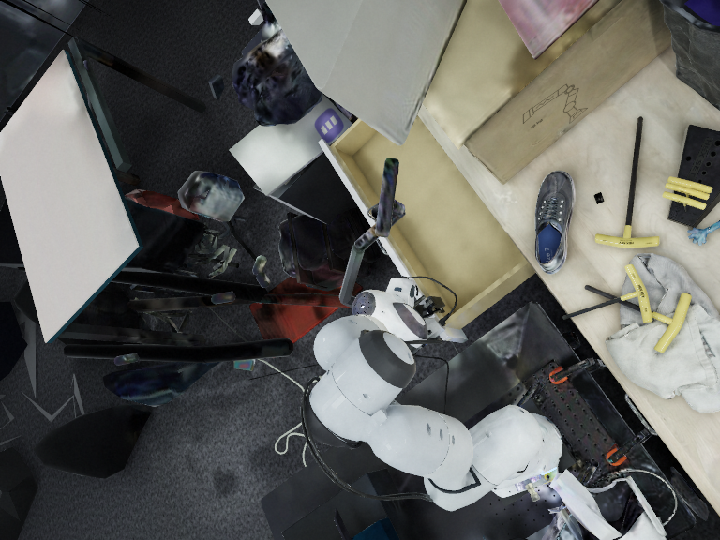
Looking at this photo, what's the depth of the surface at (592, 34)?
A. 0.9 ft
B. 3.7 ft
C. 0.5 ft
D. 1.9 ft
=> B
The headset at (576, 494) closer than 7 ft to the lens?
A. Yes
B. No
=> A
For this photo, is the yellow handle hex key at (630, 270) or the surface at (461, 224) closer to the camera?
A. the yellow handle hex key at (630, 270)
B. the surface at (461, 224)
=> A
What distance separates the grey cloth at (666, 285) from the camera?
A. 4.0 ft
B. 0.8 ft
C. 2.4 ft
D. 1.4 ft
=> A
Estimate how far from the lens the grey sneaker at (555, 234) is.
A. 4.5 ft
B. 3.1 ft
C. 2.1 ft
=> A
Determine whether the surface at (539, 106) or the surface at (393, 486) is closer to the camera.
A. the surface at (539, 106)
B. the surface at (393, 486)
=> A
